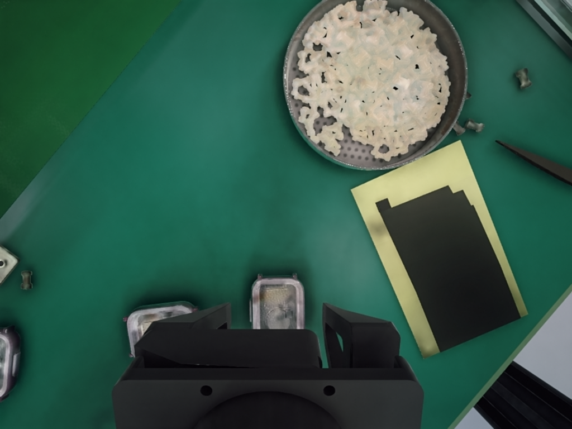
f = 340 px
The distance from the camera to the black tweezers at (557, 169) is 22.6cm.
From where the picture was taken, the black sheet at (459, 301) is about 23.1cm away.
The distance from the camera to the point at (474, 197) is 23.0cm.
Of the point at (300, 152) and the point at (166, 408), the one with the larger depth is the point at (300, 152).
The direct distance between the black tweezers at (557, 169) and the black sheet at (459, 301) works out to 11.1cm.
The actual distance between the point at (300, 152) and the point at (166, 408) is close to 16.8cm.
